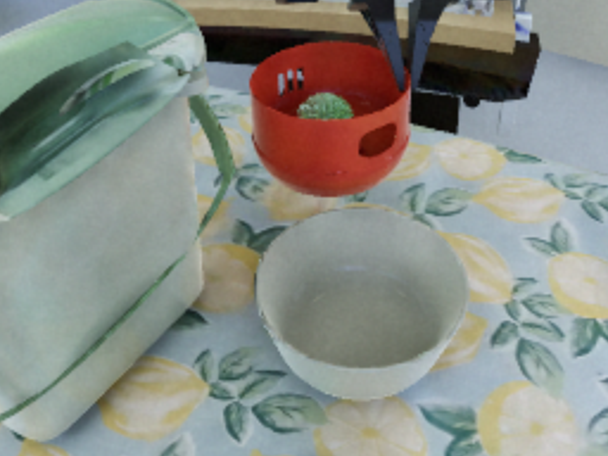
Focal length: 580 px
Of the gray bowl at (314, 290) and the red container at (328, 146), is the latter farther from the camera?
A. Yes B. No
B
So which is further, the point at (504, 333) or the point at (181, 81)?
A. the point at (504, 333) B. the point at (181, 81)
A
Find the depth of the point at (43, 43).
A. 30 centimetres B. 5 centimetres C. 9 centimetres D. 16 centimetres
A
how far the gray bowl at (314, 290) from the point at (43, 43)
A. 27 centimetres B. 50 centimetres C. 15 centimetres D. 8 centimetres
A
